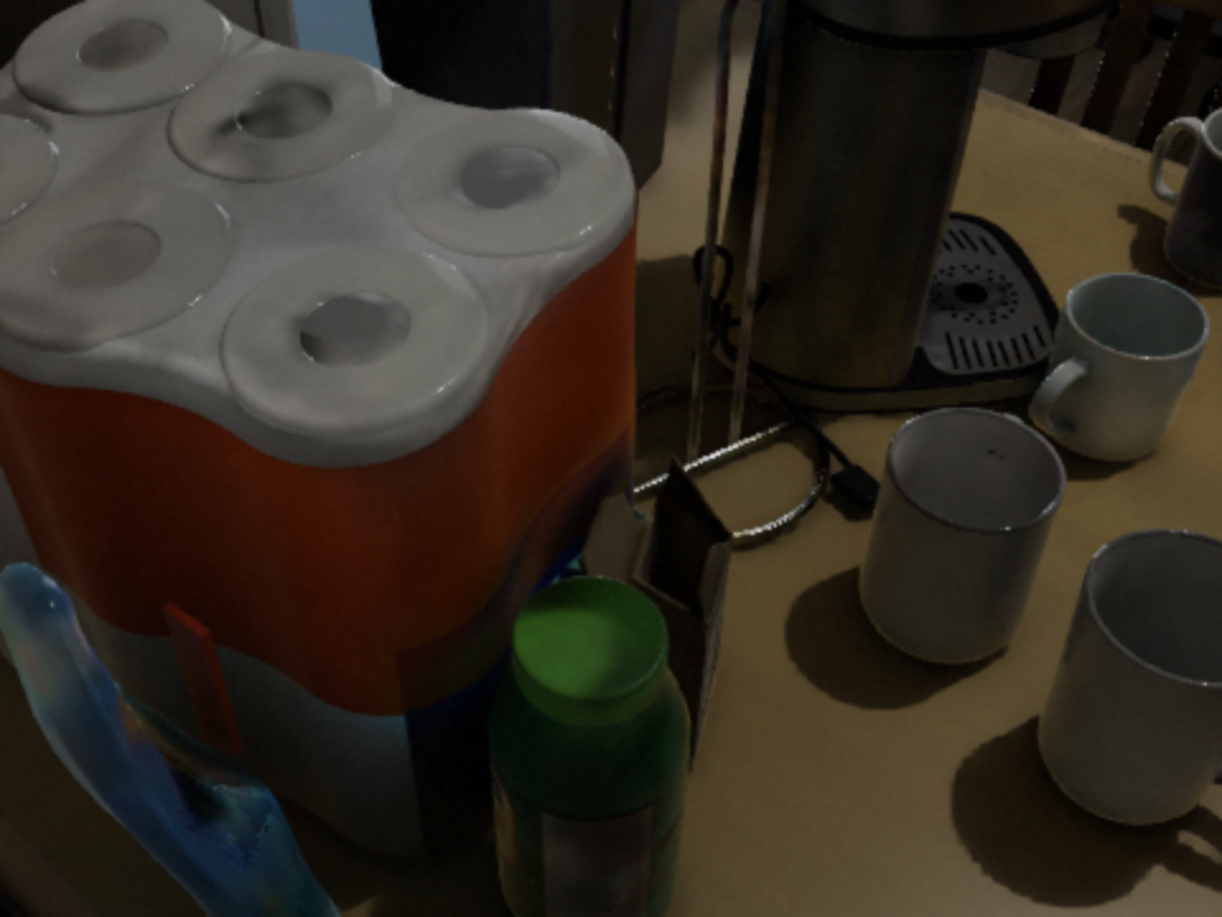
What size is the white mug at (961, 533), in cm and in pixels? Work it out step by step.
Real size: about 13.4 cm
Opposite edges: (932, 662), (990, 410)
Size in pixels = sqrt((990 - 932)^2 + (662 - 410)^2) = 259 px
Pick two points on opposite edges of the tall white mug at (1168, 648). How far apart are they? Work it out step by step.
Real size: about 13.9 cm
Opposite edges: (1168, 527), (1168, 819)
Size in pixels = 819 - 527 = 292 px
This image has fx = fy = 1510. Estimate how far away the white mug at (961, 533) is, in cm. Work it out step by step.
Distance = focal length * real size / size in pixels = 1510 * 13.4 / 259 = 78.1 cm
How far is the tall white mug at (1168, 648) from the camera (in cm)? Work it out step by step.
Distance = focal length * real size / size in pixels = 1510 * 13.9 / 292 = 71.9 cm
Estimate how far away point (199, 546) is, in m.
0.619
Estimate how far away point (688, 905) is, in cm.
71.0
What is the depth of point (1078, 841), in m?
0.723
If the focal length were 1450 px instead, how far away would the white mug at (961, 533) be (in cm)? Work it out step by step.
Distance = focal length * real size / size in pixels = 1450 * 13.4 / 259 = 75.0 cm
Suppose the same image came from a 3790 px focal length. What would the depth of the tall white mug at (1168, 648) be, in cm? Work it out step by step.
Distance = focal length * real size / size in pixels = 3790 * 13.9 / 292 = 180.4 cm
